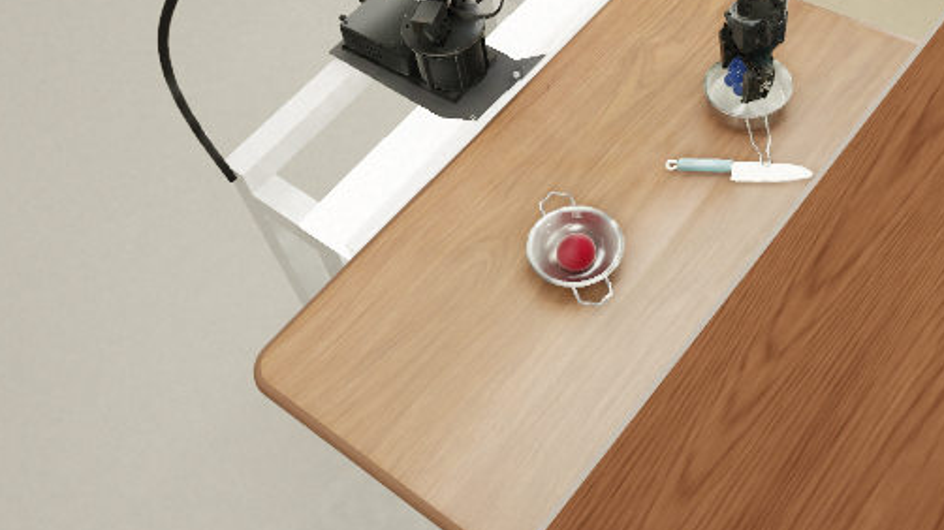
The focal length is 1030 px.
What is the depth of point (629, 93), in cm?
120.6
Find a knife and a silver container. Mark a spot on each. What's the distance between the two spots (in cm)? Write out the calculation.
Knife: at (749, 171), depth ≈ 110.2 cm
Silver container: at (604, 228), depth ≈ 107.7 cm
Difference across the image ≈ 16.9 cm
Depth difference = 110.2 - 107.7 = 2.5 cm
Distance = √(difference across the image² + depth difference²) = √(16.9² + 2.5²) = 17.1 cm
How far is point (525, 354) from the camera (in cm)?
102.3
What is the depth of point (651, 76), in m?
1.216
